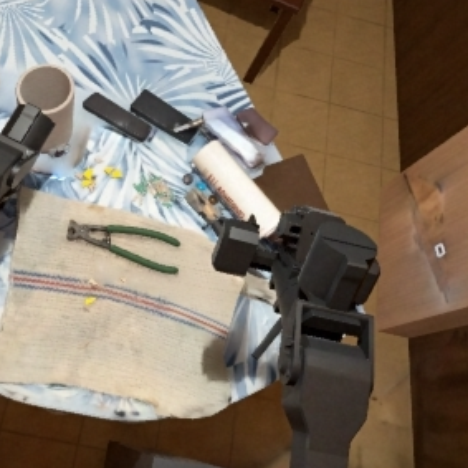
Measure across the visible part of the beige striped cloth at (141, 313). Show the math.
Physical size: about 35.0 cm
Endpoints: (13, 285), (228, 333)
Apparent size = sqrt((228 - 13)^2 + (333 - 285)^2) = 220 px
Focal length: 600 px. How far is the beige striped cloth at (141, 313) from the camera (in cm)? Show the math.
Depth = focal length * physical size / apparent size = 600 * 35.0 / 220 = 95.5 cm
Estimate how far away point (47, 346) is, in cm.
91.1
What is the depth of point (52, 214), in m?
0.996
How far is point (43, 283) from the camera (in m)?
0.949
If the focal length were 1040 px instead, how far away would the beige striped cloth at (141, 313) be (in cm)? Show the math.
Depth = focal length * physical size / apparent size = 1040 * 35.0 / 220 = 165.5 cm
